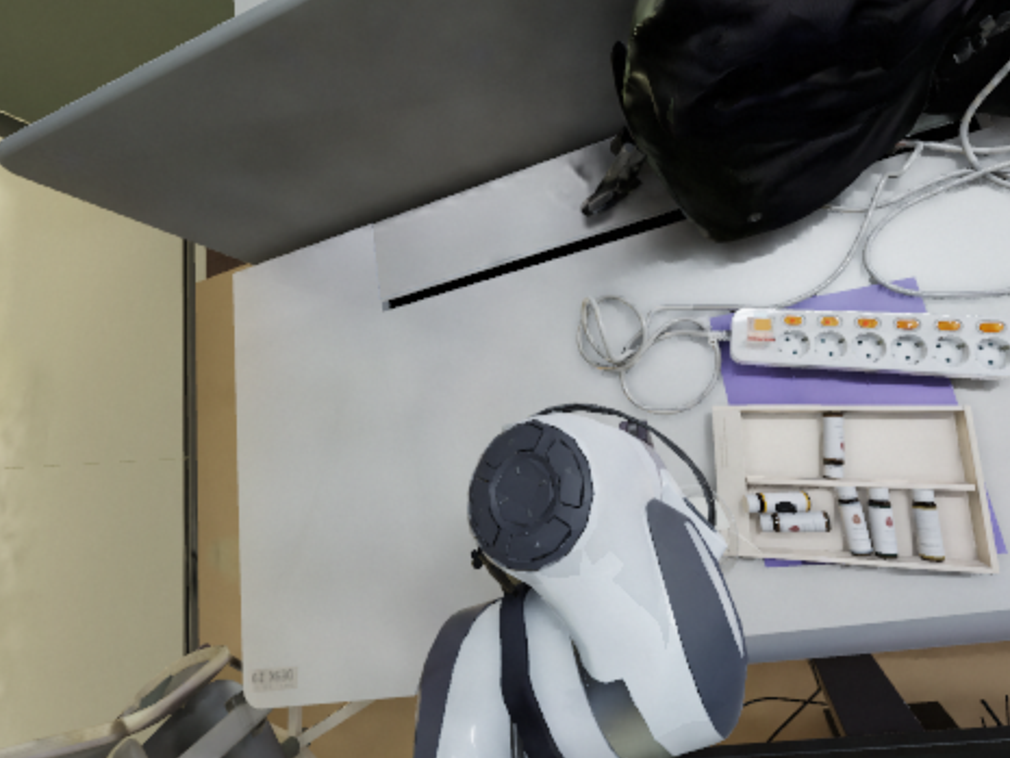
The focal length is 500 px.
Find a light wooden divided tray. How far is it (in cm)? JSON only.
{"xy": [930, 433], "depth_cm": 61.3}
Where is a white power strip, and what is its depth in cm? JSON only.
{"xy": [756, 329], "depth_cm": 66.3}
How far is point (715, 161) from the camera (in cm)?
58.1
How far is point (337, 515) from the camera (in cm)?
84.1
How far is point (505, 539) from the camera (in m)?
0.24
